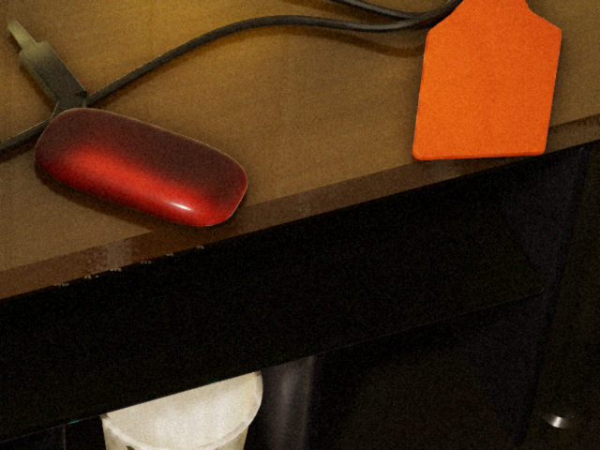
Is the camera more than 2 m away from the orange spatula at (487,88)? Yes or no? No.
how far is it the orange spatula at (487,88) to the black cable at (370,7) Just about 0.070 m.
Please tell me the depth of the black cable at (370,7) as seen from the camera. It's roughly 1.060 m from the lens.
Measure the straight-line distance from the spot at (447,187) to the spot at (280,344). Approximately 0.127 m.
I need the actual distance from the spot at (407,208) to the spot at (427,139), not the on-screen one. Around 0.136 m, point to point.
What's the camera's distance to the spot at (447,187)? 1.151 m.
At what distance from the camera does the spot at (427,139) appear? Around 1.008 m.
